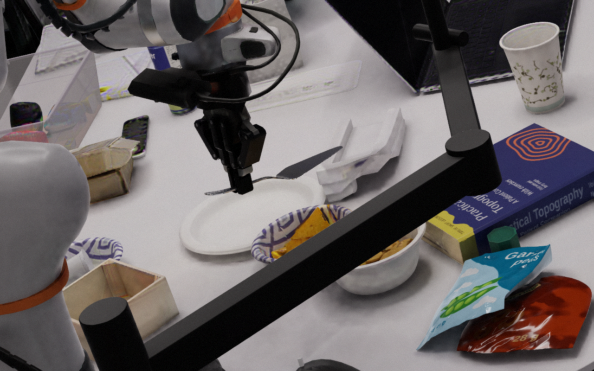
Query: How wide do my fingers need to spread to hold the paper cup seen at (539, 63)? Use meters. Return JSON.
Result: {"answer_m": 0.07}
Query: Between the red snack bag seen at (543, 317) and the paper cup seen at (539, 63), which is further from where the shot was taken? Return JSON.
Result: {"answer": "paper cup"}
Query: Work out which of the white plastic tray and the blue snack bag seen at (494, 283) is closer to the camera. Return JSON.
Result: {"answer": "blue snack bag"}
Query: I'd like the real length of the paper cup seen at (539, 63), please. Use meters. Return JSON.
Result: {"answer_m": 0.13}
